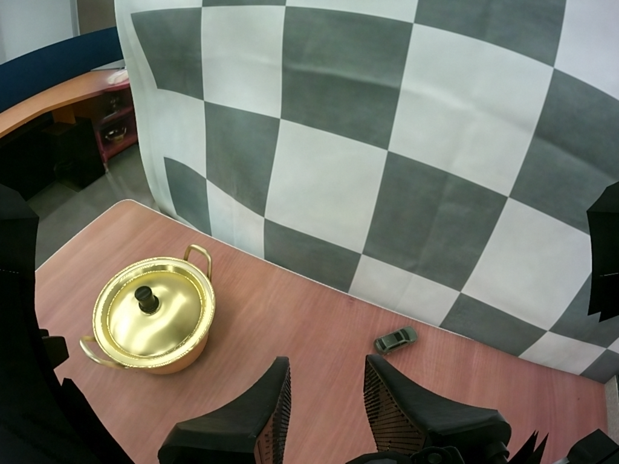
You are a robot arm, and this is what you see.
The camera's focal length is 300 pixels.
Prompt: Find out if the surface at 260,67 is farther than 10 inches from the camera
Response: Yes.

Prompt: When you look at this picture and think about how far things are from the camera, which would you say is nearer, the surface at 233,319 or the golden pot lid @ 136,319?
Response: That's the golden pot lid @ 136,319.

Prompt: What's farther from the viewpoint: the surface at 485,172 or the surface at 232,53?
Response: The surface at 232,53, it's more distant.

